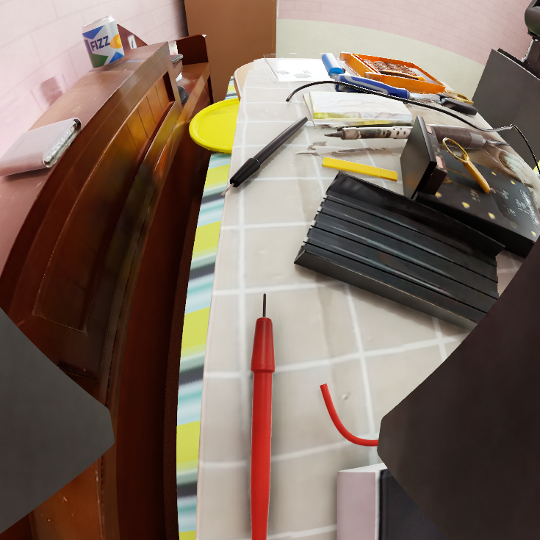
### How far off is the power bank located at (34, 148) from whoever took this picture (meters)?
0.166 m

### Q: distance between the power bank located at (34, 148) and the red test probe located at (261, 473) (meters)?
0.299 m

### What's the depth to the black ribbed cover located at (359, 252) (meters)?
0.138 m

